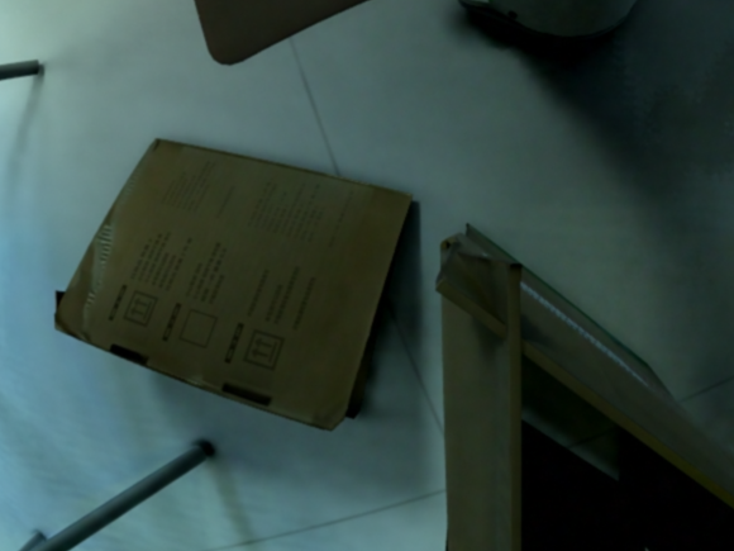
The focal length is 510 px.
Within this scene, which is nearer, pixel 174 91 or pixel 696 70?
pixel 696 70

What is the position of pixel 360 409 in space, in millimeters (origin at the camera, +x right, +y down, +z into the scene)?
(-8, 122, 454)

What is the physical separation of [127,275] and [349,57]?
0.268 m

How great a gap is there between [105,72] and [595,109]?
500mm

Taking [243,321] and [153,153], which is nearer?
[243,321]

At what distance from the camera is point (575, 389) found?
11.4 centimetres

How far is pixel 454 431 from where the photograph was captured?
0.596 feet

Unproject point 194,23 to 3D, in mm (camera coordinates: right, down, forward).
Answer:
(-185, -251, 456)

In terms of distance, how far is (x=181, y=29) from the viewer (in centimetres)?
46.0

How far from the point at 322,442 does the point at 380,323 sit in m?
0.132

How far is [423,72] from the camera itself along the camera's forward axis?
41.6 cm

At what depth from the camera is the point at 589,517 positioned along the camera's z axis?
35.0 centimetres

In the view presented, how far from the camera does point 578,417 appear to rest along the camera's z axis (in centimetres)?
41.6

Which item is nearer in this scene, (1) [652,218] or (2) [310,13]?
(1) [652,218]

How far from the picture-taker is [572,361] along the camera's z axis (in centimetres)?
13.0

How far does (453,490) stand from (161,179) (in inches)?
15.05

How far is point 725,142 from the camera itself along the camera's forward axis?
1.192 ft
